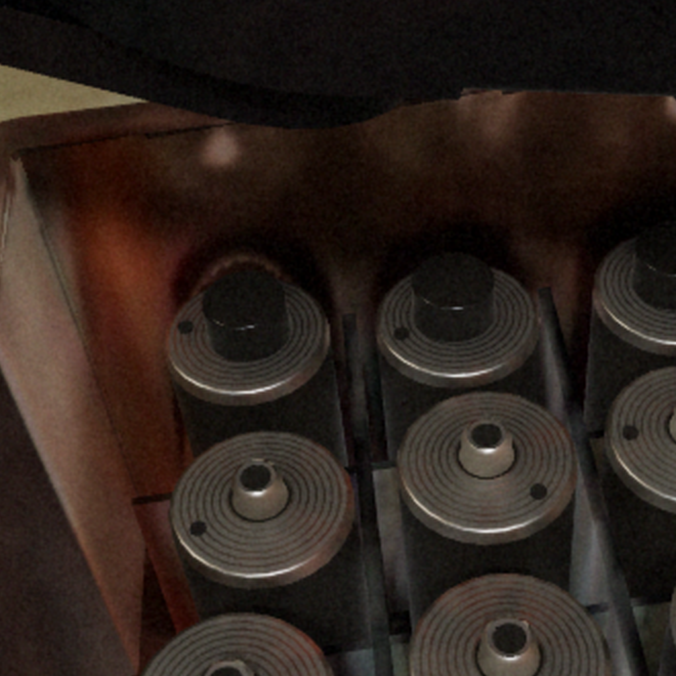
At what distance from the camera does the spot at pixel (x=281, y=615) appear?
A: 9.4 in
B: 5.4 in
A
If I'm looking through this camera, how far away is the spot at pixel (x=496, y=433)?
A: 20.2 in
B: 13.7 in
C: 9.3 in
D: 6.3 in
C
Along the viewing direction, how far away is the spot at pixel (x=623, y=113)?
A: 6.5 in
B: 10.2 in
B
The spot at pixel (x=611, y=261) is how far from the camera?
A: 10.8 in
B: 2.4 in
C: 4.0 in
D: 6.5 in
A
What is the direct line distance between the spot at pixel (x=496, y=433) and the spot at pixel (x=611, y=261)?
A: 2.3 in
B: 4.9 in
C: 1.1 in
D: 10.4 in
A
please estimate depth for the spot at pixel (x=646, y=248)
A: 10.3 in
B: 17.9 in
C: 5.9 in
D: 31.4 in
A
